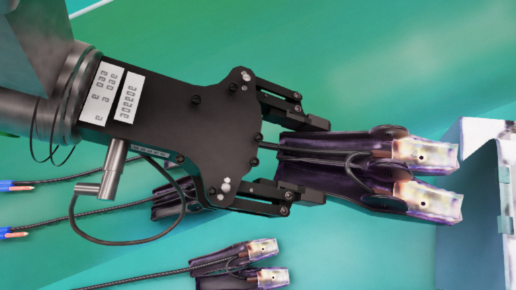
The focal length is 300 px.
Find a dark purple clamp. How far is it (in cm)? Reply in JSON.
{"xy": [347, 168], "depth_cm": 20.1}
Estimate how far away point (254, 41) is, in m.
0.525
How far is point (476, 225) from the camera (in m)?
0.248
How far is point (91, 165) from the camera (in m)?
0.497
